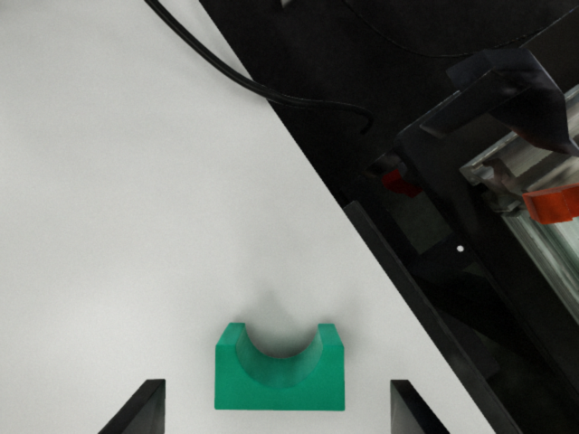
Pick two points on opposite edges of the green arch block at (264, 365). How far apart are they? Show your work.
True span ≈ 5.9 cm
Opposite edges: (215, 365), (344, 367)
Apparent span = √((344 - 215)² + (367 - 365)²) = 129 px
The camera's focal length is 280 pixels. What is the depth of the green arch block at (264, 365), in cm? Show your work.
Depth = focal length · true span / apparent span = 280 · 5.9 / 129 = 12.8 cm
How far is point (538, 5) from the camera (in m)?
0.95
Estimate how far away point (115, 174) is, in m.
0.17
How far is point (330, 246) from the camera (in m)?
0.16
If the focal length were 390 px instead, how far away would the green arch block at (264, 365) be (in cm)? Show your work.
Depth = focal length · true span / apparent span = 390 · 5.9 / 129 = 17.8 cm
